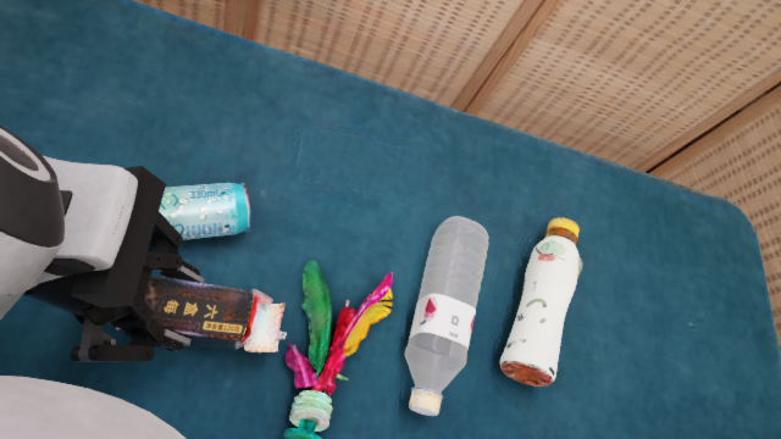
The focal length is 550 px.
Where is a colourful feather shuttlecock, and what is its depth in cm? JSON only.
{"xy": [344, 344], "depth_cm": 58.9}
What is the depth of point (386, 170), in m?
0.73
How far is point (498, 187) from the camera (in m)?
0.78
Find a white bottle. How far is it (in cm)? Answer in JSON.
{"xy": [536, 354], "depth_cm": 61.2}
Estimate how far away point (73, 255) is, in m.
0.32
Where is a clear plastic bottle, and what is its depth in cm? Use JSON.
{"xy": [452, 317], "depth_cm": 59.9}
